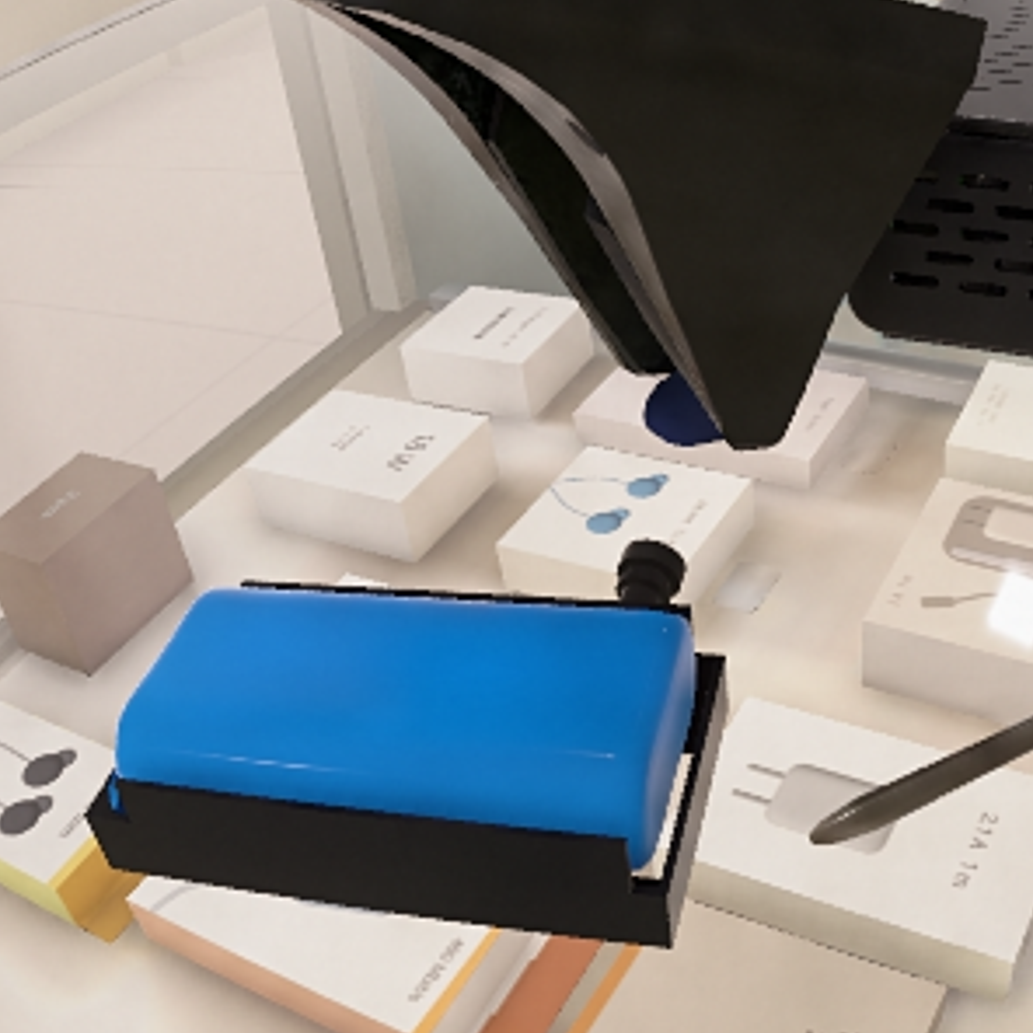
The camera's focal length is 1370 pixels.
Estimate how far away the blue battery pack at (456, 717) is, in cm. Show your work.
Real span ≈ 7.4 cm
Edges: (143, 675), (718, 753)
Apparent span = √((718 − 143)² + (753 − 675)²) = 580 px
Depth = focal length × real span ÷ apparent span = 1370 × 7.4 ÷ 580 = 17.5 cm
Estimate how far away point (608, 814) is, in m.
0.148
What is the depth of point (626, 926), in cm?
15.4
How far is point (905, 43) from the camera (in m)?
0.176
